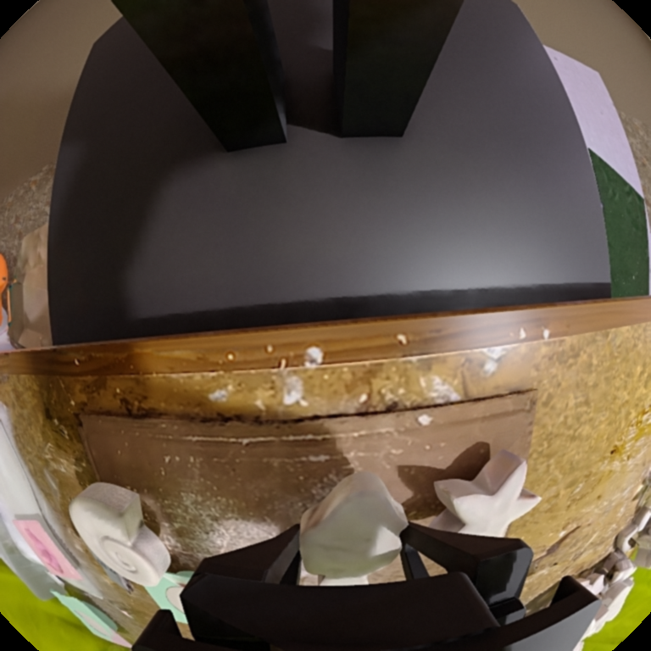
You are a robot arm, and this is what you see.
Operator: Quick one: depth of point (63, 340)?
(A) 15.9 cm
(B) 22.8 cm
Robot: B
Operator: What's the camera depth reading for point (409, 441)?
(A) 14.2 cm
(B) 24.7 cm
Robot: A
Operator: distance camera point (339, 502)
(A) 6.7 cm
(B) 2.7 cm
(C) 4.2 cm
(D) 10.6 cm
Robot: D
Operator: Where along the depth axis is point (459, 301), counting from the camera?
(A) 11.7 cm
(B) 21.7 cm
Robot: B
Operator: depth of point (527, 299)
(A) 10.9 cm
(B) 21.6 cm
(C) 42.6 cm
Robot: B
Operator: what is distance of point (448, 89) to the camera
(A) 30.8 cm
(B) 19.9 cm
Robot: B
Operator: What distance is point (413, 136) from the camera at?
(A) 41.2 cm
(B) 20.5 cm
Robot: B
